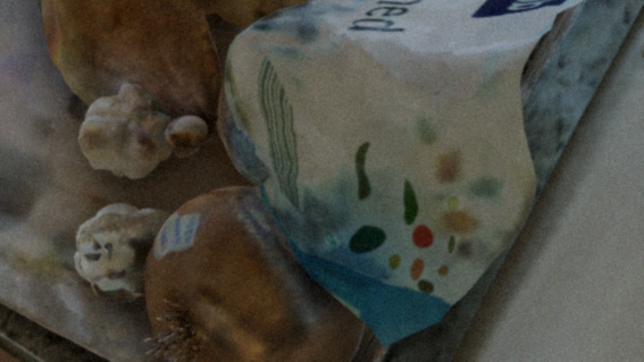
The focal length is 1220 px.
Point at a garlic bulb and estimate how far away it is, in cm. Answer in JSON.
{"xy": [149, 137], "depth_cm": 50.4}
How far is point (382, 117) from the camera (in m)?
0.426
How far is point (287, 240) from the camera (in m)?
0.459
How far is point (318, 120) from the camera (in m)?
0.432
